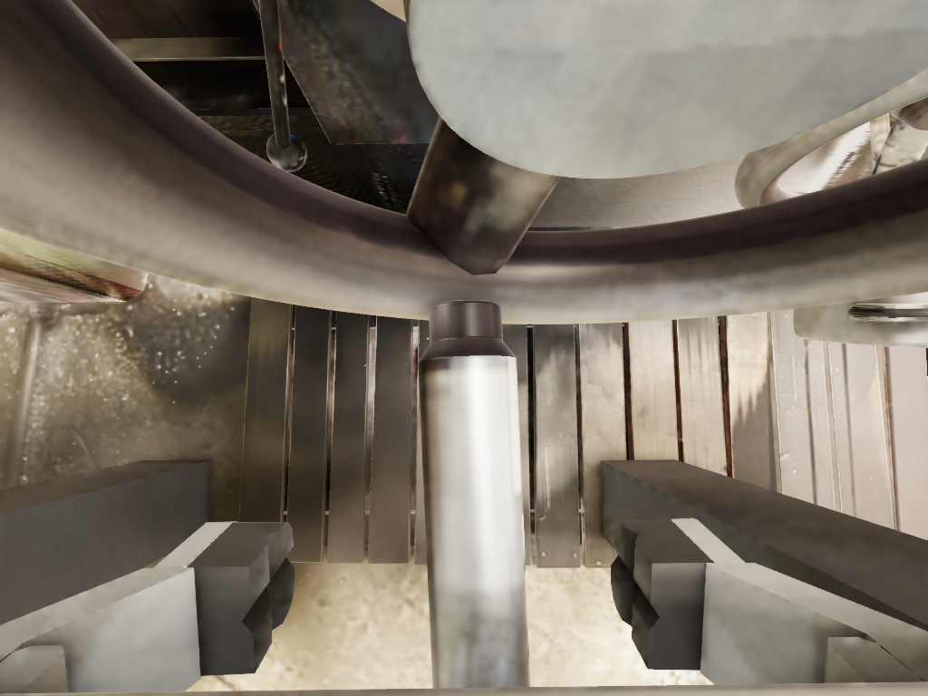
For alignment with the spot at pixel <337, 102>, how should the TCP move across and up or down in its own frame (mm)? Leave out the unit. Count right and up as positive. [-96, 211]
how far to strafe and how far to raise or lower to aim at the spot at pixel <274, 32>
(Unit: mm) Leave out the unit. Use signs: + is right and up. [-99, 196]
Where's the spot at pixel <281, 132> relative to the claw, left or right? left
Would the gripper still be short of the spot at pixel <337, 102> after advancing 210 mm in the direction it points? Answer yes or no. yes
